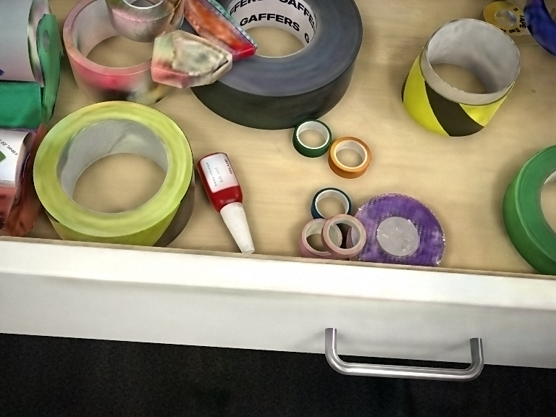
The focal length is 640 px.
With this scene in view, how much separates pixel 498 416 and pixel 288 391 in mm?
389

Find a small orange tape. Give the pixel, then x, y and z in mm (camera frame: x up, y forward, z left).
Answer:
[352, 143], at (55, 536, -62)

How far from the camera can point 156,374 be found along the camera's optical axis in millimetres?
1158

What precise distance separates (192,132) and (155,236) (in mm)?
116

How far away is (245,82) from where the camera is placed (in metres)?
0.507

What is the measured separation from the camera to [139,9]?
0.498 meters

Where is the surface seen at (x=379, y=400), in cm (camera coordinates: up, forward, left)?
(-35.2, 116.7, -18.6)

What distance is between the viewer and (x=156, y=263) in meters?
0.374

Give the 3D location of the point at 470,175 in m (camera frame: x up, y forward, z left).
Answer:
(0.028, 0.541, -0.164)

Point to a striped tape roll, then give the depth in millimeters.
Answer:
[428, 90], 527 millimeters

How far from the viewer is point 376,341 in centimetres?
46.0

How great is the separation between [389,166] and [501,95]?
0.106 metres

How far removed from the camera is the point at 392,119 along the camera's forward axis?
56.1 cm

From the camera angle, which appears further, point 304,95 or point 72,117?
point 304,95

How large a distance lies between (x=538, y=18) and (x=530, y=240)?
226 millimetres

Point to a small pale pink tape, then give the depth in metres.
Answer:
(355, 224), 0.480 metres

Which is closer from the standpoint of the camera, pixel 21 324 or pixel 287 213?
pixel 21 324

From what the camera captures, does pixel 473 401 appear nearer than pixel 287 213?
No

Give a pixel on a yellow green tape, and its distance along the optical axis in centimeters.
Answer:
(77,151), 48.6 centimeters

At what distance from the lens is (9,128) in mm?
505

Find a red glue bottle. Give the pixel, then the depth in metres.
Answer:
(224, 179), 0.495 metres

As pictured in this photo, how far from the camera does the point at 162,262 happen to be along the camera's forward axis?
1.228 feet
